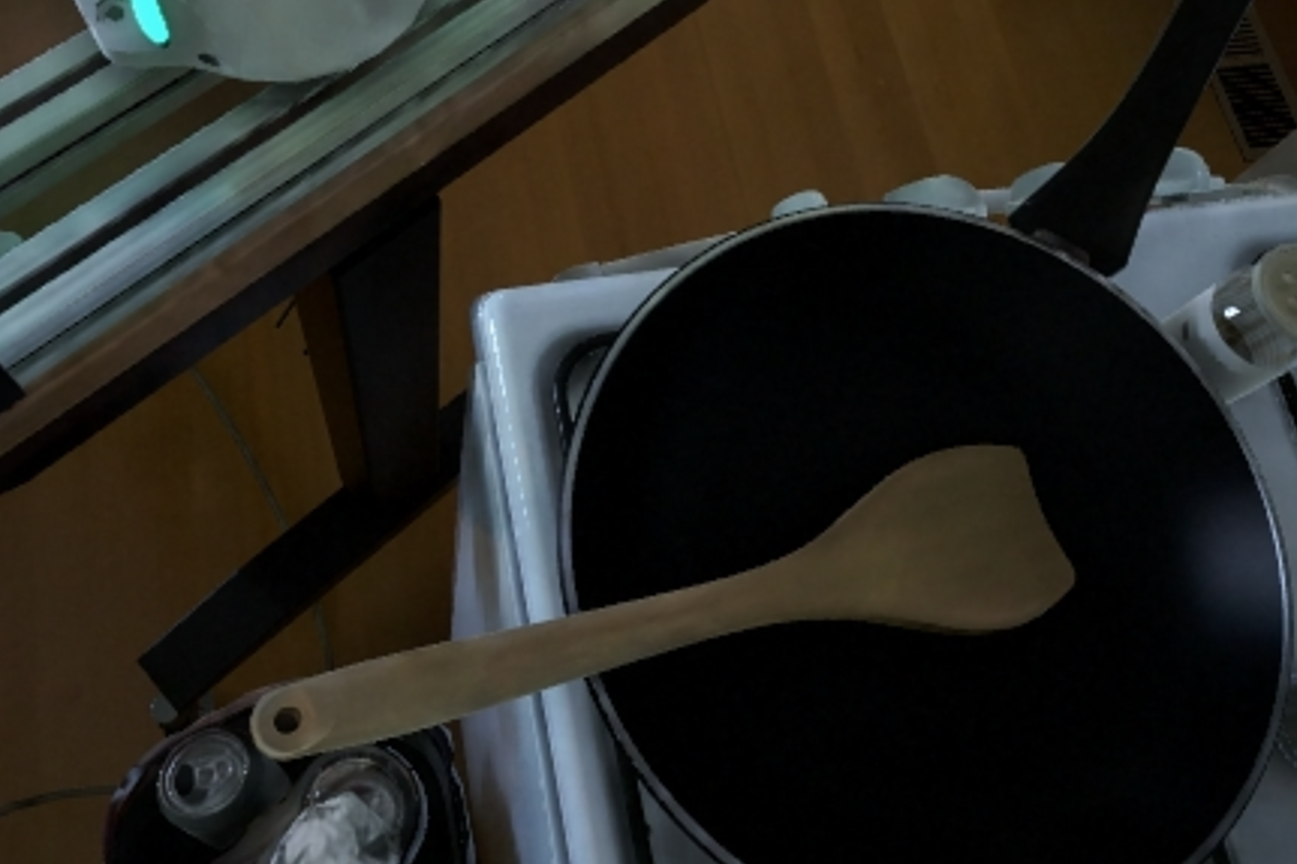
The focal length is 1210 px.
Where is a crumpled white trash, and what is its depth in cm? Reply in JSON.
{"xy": [332, 856], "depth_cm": 61.4}
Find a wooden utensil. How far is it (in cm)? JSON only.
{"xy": [958, 564], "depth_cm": 45.4}
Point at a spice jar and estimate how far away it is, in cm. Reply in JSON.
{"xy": [1253, 326], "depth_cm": 45.5}
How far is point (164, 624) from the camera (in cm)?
133.7
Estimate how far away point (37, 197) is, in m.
0.56
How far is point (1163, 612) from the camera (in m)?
0.46
